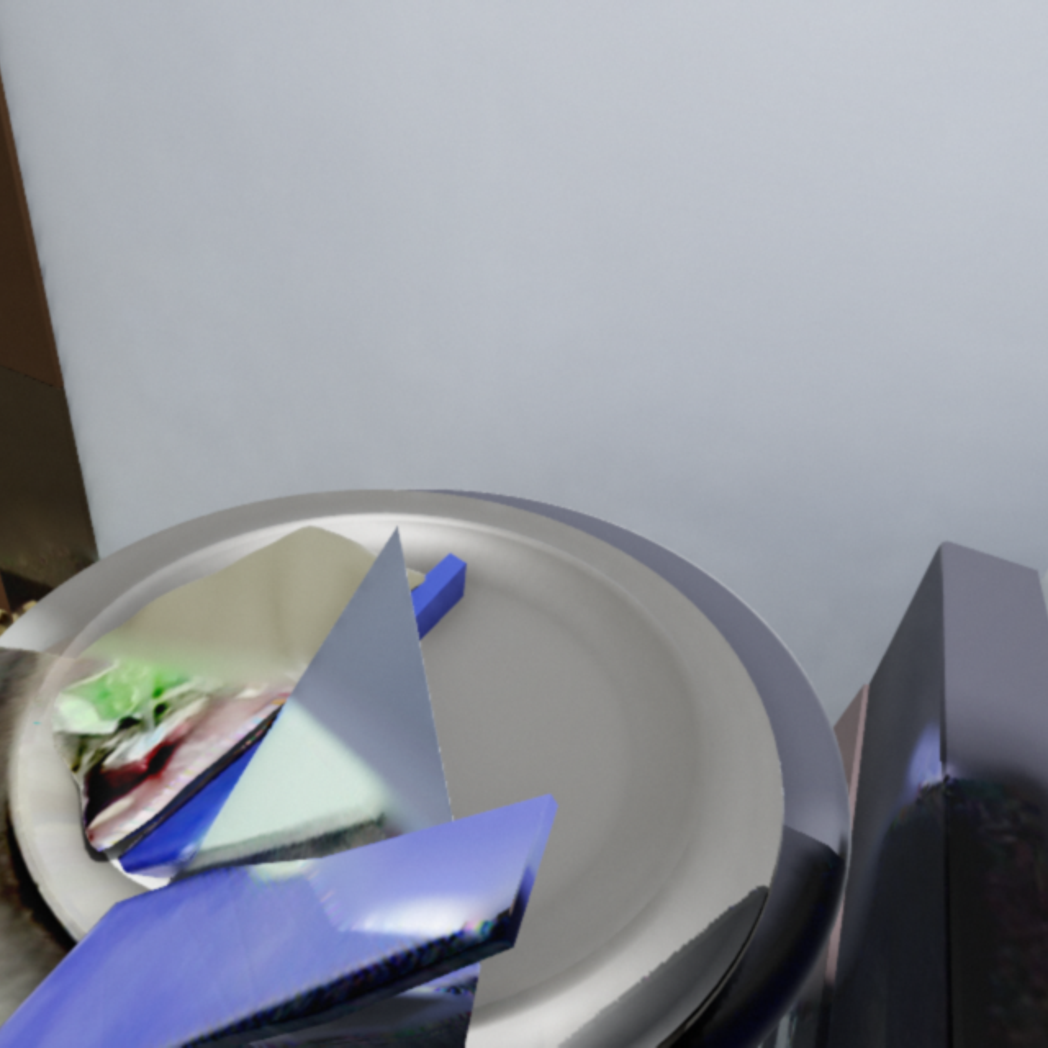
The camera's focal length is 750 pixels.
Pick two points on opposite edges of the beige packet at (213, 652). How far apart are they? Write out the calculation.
Real size: about 12.2 cm
Edges: (75, 777), (343, 537)
Size in the image = sqrt((343 - 75)^2 + (777 - 537)^2) = 360 px
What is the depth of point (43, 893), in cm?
16.6
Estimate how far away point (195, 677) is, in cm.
21.8
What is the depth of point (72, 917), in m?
0.162
